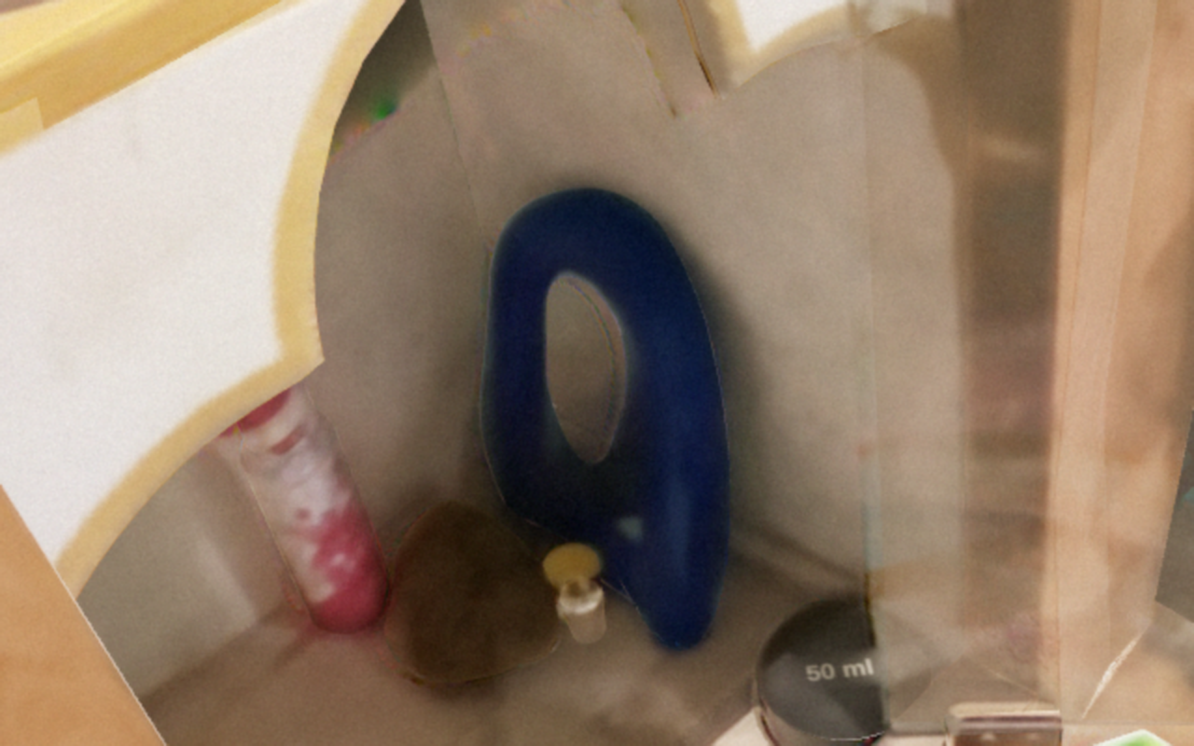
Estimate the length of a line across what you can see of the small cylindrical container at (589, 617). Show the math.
Real size ≈ 3.1 cm
Edges: (571, 578), (600, 639)
Apparent size = sqrt((600 - 571)^2 + (639 - 578)^2) = 68 px
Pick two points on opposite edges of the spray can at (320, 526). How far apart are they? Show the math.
Real size ≈ 4.2 cm
Edges: (278, 545), (365, 507)
Apparent size = sqrt((365 - 278)^2 + (545 - 507)^2) = 95 px
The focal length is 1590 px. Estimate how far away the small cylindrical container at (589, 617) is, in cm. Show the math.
Depth = focal length * real size / apparent size = 1590 * 3.1 / 68 = 72.5 cm
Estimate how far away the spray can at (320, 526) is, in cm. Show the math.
Depth = focal length * real size / apparent size = 1590 * 4.2 / 95 = 70.3 cm
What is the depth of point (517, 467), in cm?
78.0
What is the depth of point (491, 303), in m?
0.74
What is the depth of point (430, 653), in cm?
68.8
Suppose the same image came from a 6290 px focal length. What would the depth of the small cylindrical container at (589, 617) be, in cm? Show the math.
Depth = focal length * real size / apparent size = 6290 * 3.1 / 68 = 286.8 cm
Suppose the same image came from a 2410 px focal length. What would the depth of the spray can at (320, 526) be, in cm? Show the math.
Depth = focal length * real size / apparent size = 2410 * 4.2 / 95 = 106.5 cm
